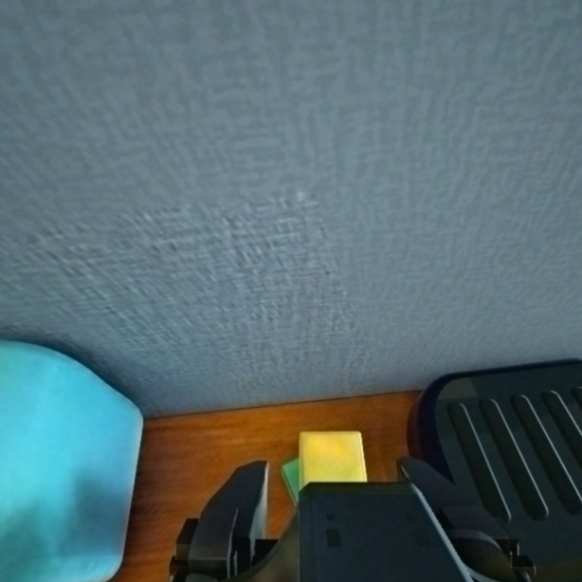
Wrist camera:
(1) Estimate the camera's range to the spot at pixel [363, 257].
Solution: 15.3 centimetres
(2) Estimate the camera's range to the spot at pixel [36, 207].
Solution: 11.7 centimetres
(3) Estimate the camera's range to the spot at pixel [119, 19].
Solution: 7.9 centimetres
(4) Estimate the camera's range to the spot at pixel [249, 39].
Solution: 8.4 centimetres
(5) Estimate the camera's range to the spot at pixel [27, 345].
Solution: 16.4 centimetres
